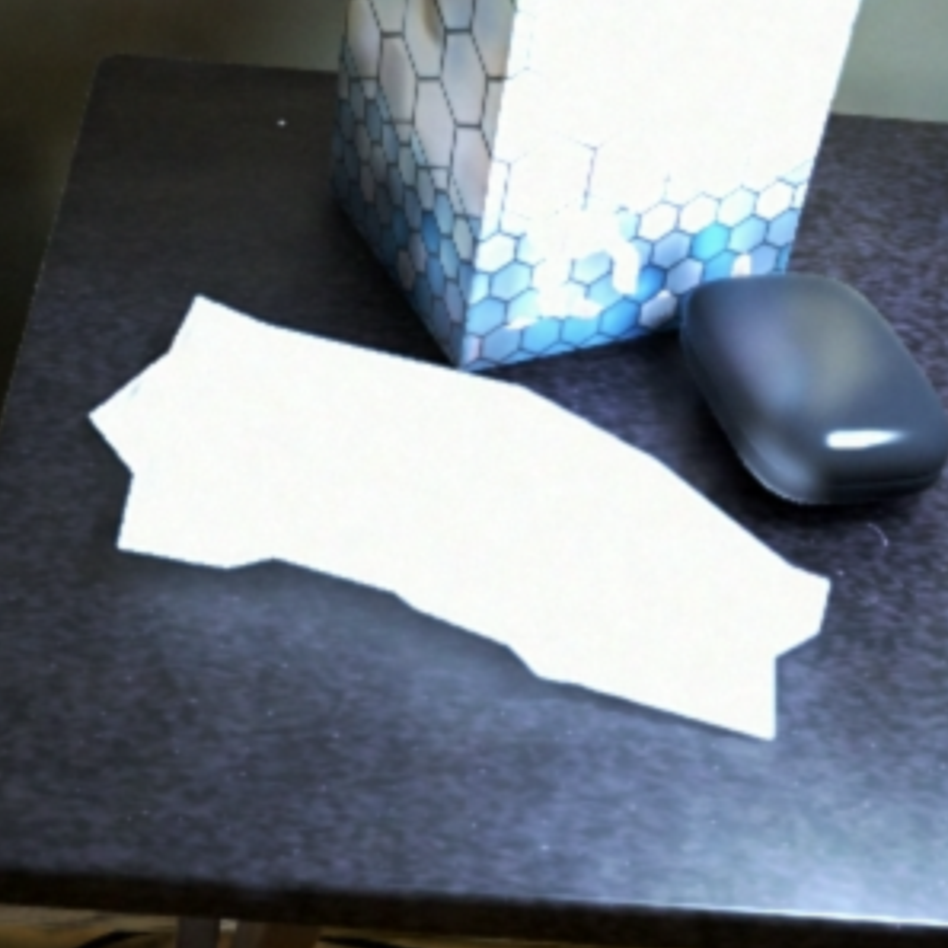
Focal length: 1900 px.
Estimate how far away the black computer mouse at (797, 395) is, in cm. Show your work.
Physical span ~ 5.9 cm
Edge pixels: (727, 436), (899, 338)
Span in pixels = sqrt((899 - 727)**2 + (436 - 338)**2) = 198 px
Depth = focal length * physical span / span in pixels = 1900 * 5.9 / 198 = 56.6 cm
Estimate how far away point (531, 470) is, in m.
0.53
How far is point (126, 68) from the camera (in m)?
0.70
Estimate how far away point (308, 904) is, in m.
0.43
